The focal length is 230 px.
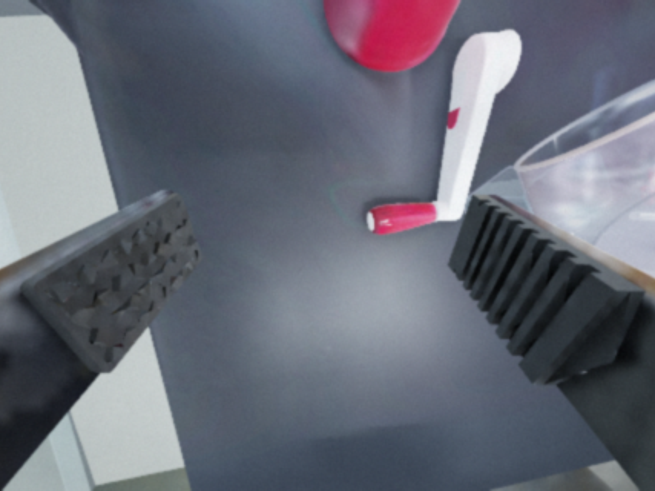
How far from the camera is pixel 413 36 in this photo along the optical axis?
17.7 cm

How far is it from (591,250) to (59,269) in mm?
87

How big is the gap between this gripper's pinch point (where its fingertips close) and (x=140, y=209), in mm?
47

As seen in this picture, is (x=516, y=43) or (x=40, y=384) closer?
(x=40, y=384)

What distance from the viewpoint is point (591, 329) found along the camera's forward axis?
36 millimetres

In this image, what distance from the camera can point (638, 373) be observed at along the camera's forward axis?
0.03m

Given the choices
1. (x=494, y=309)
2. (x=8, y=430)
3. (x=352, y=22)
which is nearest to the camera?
(x=8, y=430)

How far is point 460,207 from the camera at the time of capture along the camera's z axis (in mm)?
215

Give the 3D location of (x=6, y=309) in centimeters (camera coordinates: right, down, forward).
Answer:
(-4.3, 0.8, 3.2)

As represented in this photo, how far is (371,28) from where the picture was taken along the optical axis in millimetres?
172

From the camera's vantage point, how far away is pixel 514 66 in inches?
7.19

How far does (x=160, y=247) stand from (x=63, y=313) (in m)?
0.02

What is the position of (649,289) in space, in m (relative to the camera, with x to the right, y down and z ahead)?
(0.045, 0.006, 0.032)

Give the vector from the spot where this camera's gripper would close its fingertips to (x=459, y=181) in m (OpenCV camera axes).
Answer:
(0.117, -0.053, 0.136)

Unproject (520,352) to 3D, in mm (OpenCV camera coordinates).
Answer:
(41, 22, 49)

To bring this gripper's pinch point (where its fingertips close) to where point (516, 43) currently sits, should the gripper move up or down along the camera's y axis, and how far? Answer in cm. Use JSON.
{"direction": "up", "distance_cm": 15.1}

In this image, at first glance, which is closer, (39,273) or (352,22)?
(39,273)

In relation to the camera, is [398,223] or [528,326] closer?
[528,326]

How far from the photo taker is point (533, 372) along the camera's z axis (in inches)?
1.74

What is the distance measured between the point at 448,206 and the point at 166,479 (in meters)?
0.89

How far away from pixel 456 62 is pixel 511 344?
0.839 ft

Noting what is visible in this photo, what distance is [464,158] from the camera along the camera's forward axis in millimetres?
201

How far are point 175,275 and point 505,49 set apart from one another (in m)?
0.26

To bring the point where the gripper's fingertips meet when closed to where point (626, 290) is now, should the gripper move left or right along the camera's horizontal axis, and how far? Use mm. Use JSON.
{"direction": "right", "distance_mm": 40}

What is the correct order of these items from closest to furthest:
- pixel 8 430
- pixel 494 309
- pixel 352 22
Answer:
pixel 8 430 < pixel 494 309 < pixel 352 22

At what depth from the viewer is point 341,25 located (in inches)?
7.27

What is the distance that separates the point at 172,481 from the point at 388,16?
0.96 m
